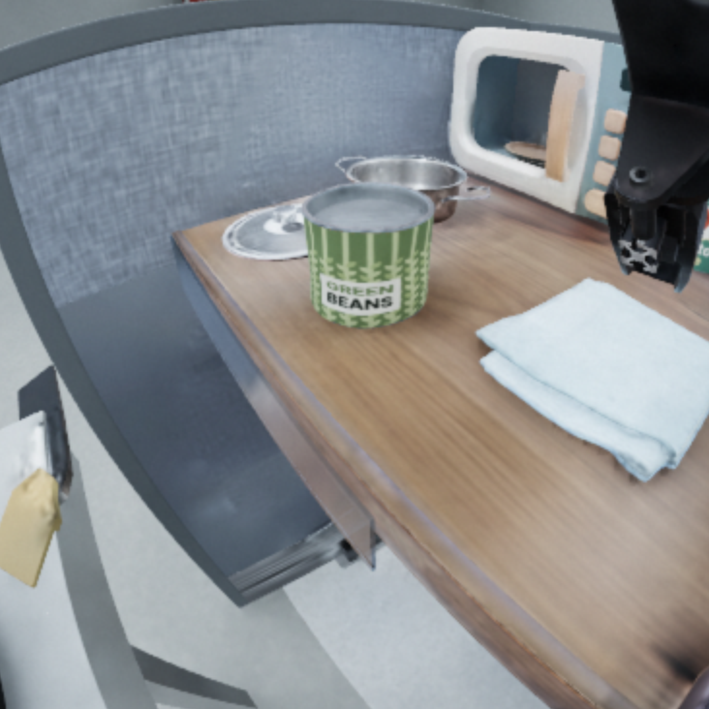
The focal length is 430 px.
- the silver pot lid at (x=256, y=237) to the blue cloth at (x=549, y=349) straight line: 0.198 metres
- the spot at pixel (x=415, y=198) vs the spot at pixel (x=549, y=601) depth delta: 0.107 metres
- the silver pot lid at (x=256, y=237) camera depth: 0.277 metres
